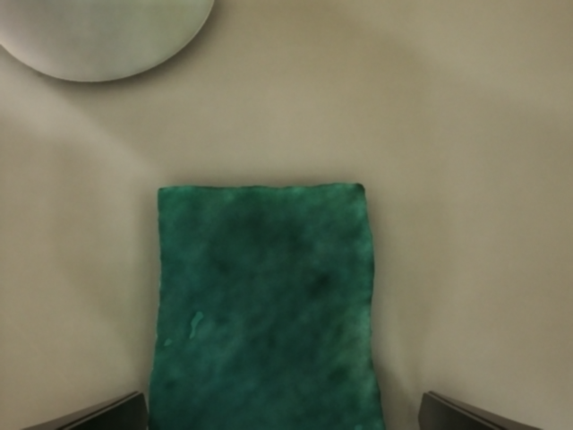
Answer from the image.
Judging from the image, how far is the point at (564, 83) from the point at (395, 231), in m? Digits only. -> 0.086
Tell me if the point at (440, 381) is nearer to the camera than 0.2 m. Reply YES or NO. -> YES
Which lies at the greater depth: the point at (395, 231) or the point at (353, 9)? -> point at (353, 9)
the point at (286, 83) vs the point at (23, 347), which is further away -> point at (286, 83)
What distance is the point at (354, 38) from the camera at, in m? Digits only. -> 0.170
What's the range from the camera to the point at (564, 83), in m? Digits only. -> 0.163
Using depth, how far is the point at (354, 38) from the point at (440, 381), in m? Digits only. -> 0.123
